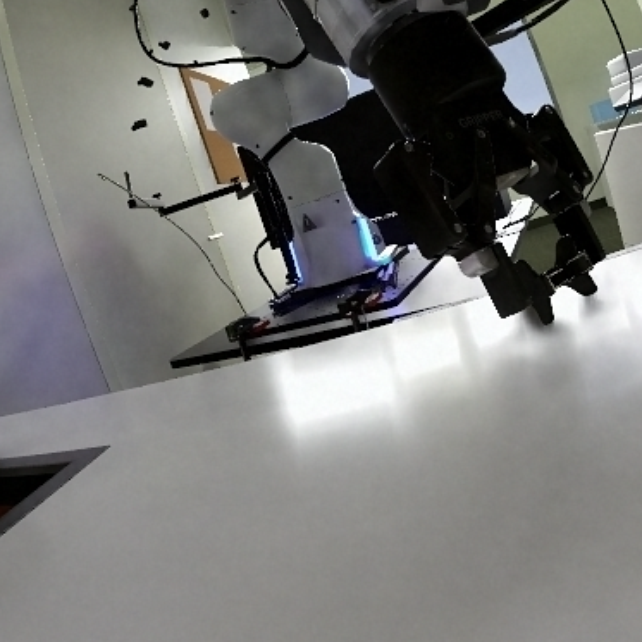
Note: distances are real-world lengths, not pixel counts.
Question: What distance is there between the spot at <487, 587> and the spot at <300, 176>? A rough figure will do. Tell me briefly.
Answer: About 82 centimetres apart.

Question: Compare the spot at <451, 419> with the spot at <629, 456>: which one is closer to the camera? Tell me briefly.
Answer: Should be the spot at <629, 456>.

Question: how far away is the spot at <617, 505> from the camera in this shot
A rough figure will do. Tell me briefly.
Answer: Roughly 12 centimetres.

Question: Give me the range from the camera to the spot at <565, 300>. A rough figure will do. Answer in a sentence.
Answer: The camera is 30 centimetres from the spot at <565, 300>.

